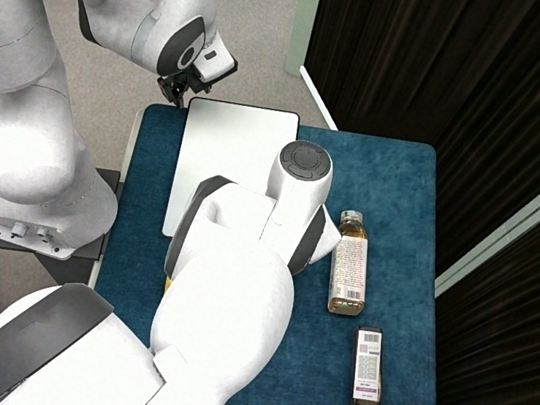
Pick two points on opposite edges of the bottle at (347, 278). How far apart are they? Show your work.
Real size ≈ 16.9 cm
Opposite edges: (345, 314), (351, 220)
Size in the image = √((351 − 345)² + (314 − 220)²) = 94 px
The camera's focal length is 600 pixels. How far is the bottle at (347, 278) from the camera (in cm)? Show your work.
Distance = focal length × real size ÷ size in the image = 600 × 16.9 ÷ 94 = 107.9 cm
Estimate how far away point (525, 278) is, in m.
1.157
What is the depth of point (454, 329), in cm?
145.9
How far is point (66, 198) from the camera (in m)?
0.900
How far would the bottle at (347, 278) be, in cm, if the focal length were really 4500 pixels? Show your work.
Distance = focal length × real size ÷ size in the image = 4500 × 16.9 ÷ 94 = 809.0 cm
